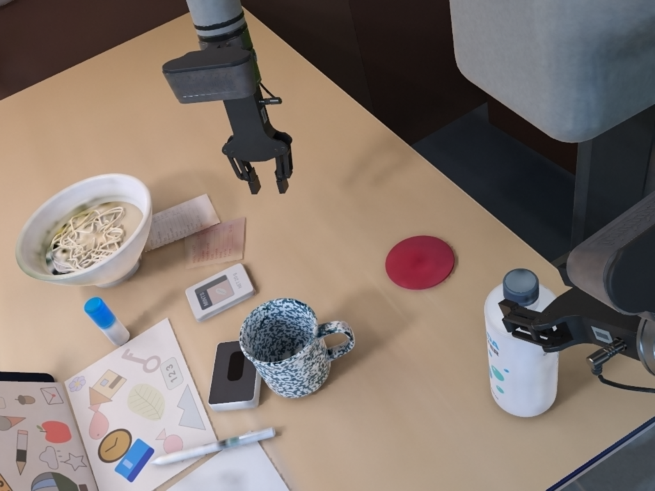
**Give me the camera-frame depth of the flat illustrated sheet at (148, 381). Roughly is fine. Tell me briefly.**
Maybe 32 in.

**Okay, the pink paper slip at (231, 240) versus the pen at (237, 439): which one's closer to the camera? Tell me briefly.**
Should be the pen.

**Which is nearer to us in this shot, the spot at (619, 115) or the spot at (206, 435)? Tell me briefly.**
Looks like the spot at (619, 115).

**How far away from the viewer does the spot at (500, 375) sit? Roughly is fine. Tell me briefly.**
Roughly 25 in.

